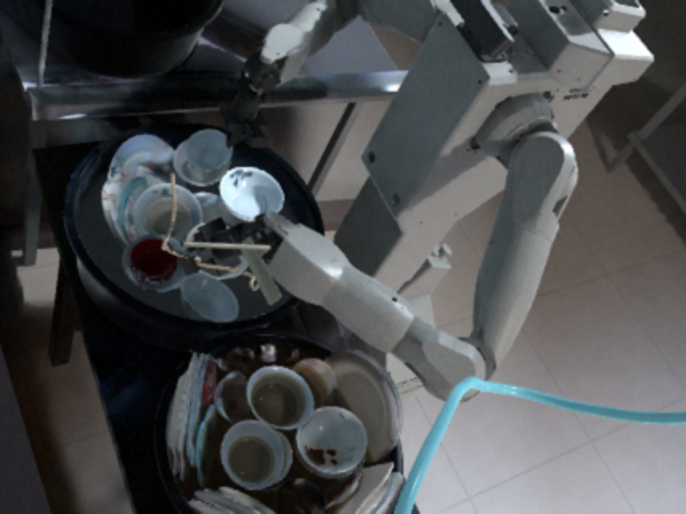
The direct distance between the stained white bowl at pixel column 328, row 436 and the large white bowl at pixel column 243, row 190 works out to sixty-four centimetres.
The depth at the small bowl at pixel column 208, row 146 is one hundred eighty-seven centimetres.
Comparing the large white bowl at pixel column 243, row 190 and the plate at pixel column 182, row 383, the smaller distance from the camera belongs to the plate.
Measured point to point, the pale blue bowl at pixel column 204, row 312 and the small bowl at pixel column 208, row 146 are forty-one centimetres apart.
The camera sees the spot at column 481, row 146 at a depth of one hundred fifty-six centimetres.
From the camera's viewpoint, the closer of the pale blue bowl at pixel column 204, row 312 and the spot at column 320, row 60 is the pale blue bowl at pixel column 204, row 312.
